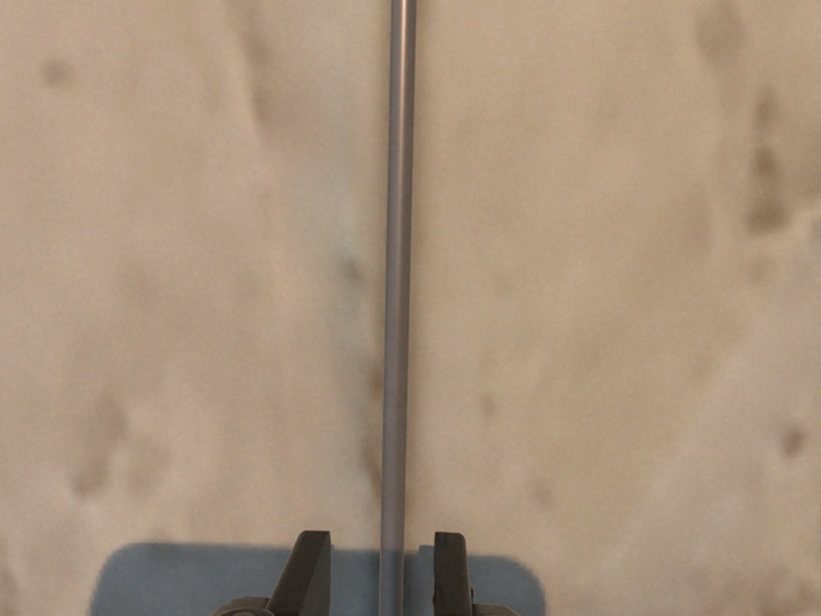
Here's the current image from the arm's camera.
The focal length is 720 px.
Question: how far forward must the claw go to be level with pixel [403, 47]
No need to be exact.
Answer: 3 cm.

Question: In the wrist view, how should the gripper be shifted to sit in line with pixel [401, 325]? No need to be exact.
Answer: 0 cm to the right, 5 cm up.

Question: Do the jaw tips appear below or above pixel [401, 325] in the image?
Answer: Below.

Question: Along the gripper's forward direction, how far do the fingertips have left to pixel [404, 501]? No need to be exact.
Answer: 3 cm.

